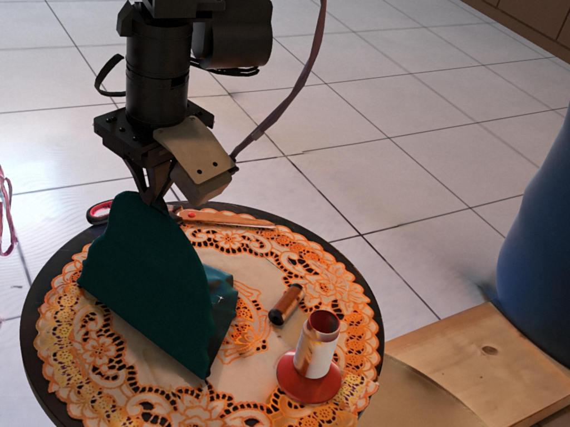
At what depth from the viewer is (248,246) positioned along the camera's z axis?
2.813 feet

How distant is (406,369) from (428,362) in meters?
0.067

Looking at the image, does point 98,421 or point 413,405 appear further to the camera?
point 413,405

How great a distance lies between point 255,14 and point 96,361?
39.7cm

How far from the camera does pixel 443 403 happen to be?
56.92 inches

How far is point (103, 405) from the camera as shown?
637 millimetres

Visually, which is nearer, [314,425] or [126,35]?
[126,35]

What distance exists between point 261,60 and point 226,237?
0.332 m

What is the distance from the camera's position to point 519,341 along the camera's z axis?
1639 millimetres

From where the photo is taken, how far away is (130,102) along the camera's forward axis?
0.577 m

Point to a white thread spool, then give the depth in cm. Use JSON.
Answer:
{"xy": [302, 381], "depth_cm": 67.9}

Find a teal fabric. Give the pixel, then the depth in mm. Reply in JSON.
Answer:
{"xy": [181, 320], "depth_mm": 675}

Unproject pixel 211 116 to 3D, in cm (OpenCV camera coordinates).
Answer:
(-7.4, -9.7, 62.7)

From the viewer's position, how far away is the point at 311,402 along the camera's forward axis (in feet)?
2.216

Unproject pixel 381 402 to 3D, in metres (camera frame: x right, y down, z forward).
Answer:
(0.217, 0.427, 1.421)

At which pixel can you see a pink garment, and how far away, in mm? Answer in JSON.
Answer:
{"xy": [14, 242], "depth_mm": 1051}

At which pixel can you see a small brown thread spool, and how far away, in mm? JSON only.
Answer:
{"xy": [296, 295], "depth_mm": 771}

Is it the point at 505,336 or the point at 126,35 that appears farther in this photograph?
the point at 505,336

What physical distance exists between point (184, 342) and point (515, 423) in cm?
104.6

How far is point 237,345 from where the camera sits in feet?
2.371

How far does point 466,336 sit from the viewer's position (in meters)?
1.622
